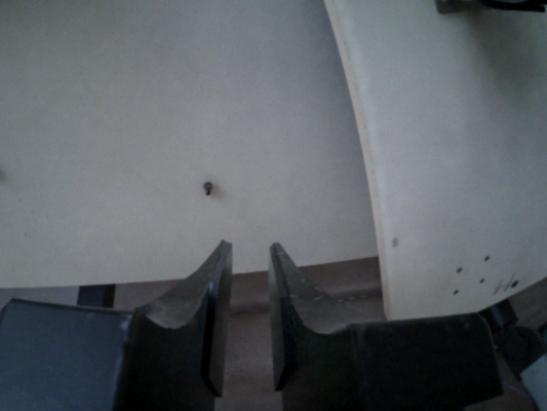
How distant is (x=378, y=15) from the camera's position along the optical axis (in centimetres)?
10.6

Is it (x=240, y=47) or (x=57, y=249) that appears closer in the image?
(x=240, y=47)

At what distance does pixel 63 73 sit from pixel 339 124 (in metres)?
0.161

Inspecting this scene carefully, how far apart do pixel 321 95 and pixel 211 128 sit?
0.065 metres

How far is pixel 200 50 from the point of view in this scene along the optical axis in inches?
5.74

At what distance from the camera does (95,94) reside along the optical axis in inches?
5.84

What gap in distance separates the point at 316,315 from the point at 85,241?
0.222 meters

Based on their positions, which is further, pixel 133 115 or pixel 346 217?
pixel 346 217

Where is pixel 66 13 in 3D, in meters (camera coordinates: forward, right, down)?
(0.114, -0.096, -0.093)

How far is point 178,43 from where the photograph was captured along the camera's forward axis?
141 millimetres

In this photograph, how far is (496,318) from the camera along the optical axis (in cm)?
40.7

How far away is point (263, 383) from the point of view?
23.27 inches

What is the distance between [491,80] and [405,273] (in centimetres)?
11.7

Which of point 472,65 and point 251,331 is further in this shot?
point 251,331

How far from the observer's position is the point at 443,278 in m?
0.189

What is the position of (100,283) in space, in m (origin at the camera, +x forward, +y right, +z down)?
(0.270, -0.163, 0.072)

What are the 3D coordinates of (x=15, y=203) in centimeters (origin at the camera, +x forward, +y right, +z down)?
(18.4, -18.7, -0.3)

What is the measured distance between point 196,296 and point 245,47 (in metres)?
0.122

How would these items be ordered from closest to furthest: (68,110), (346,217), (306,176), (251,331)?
(68,110), (306,176), (346,217), (251,331)

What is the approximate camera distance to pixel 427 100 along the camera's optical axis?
125 mm

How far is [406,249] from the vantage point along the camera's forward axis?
0.170 m

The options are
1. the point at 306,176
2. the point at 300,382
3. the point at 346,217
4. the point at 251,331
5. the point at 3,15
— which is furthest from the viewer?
the point at 251,331

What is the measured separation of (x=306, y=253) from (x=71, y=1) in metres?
0.256
